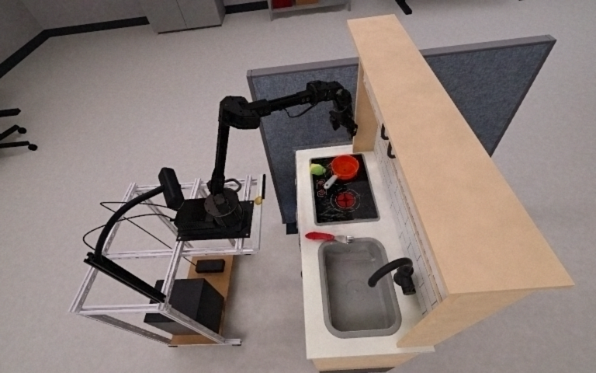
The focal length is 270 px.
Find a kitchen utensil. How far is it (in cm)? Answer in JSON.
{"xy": [343, 239], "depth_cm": 76.5}
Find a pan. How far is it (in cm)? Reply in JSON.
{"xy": [343, 164], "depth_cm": 94.2}
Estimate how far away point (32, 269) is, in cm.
159.5
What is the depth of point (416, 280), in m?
0.657
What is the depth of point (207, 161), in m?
2.013
